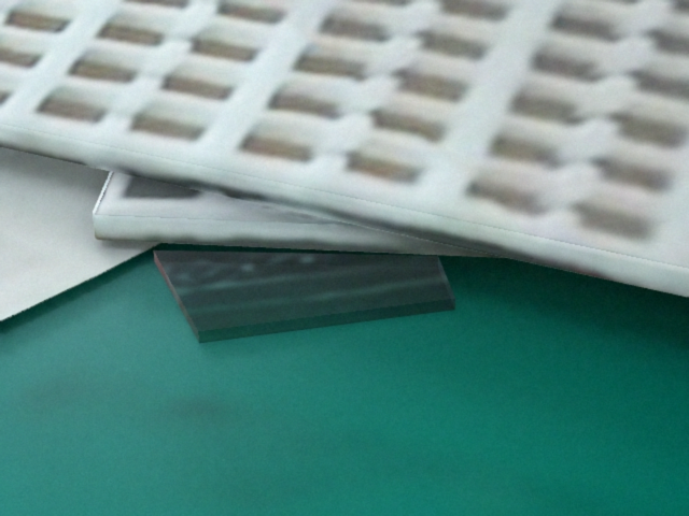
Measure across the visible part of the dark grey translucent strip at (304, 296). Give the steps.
Real span ≈ 9.7 cm
Opposite edges: (174, 296), (455, 296)
Apparent span = 455 - 174 = 281 px
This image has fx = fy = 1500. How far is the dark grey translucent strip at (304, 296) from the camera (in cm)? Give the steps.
Depth = focal length × real span / apparent span = 1500 × 9.7 / 281 = 51.8 cm
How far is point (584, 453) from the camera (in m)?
0.458
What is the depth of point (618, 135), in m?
0.512
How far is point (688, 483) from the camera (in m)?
0.446
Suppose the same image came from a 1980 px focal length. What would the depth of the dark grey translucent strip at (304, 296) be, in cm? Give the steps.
Depth = focal length × real span / apparent span = 1980 × 9.7 / 281 = 68.3 cm
